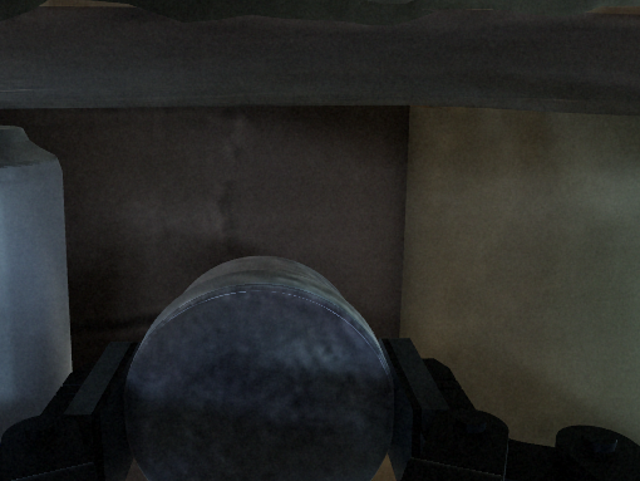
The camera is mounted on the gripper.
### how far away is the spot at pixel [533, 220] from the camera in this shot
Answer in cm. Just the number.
15.2

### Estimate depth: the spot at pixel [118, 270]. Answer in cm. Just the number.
18.1

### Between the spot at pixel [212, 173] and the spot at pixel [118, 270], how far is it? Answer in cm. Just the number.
3.9

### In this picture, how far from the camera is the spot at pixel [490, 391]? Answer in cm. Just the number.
16.7

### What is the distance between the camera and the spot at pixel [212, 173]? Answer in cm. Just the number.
18.4

